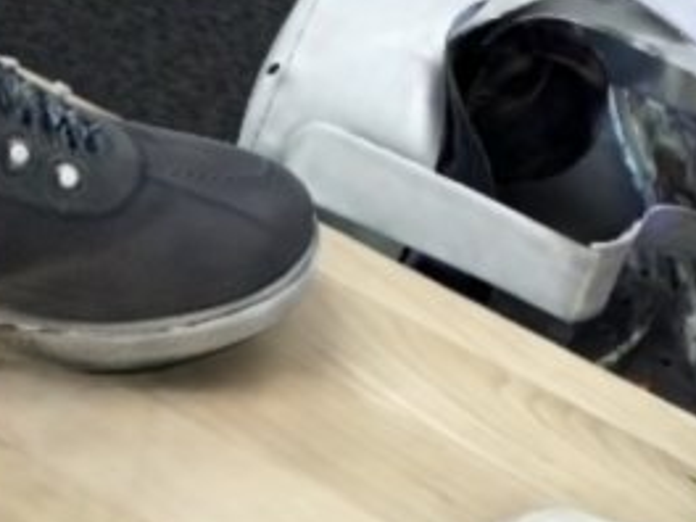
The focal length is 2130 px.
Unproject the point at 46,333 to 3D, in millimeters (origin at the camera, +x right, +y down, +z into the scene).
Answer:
(-79, 19, 552)

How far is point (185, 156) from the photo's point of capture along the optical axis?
1.891ft

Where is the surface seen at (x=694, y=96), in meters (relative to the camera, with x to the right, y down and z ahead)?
(0.144, -0.068, 0.891)

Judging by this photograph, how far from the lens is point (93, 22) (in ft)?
7.564

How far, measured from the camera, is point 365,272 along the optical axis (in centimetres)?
63.8

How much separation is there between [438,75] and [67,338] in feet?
0.933

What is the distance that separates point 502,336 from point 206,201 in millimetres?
115

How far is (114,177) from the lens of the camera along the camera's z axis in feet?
1.807

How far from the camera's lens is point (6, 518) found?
1.689 feet

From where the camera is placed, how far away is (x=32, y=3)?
229.6cm

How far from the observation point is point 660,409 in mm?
629

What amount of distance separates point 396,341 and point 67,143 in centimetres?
12.4

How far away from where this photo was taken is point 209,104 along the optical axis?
2.255m

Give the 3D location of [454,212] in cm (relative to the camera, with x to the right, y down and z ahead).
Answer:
(3.8, -1.7, 76.8)

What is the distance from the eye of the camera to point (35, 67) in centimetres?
220.7
